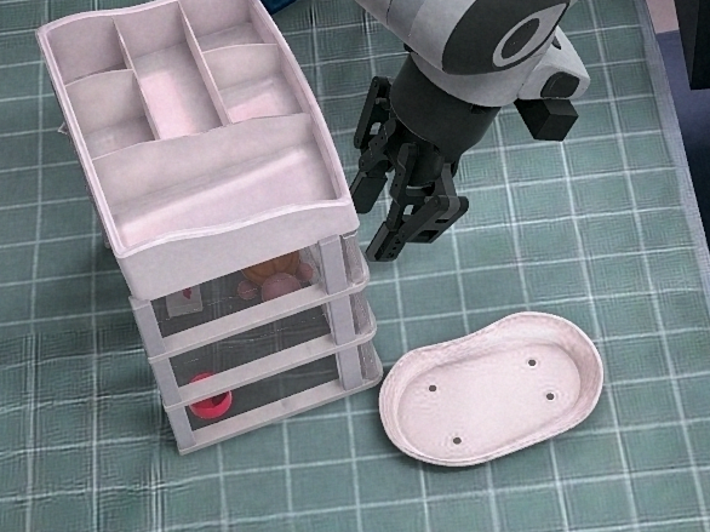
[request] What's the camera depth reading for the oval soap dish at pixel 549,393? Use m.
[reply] roughly 1.28 meters
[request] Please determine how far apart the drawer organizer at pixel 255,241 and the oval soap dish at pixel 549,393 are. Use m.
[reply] roughly 0.28 meters
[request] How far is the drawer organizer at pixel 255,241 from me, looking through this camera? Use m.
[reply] roughly 1.12 meters
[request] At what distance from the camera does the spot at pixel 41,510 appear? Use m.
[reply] roughly 1.26 meters
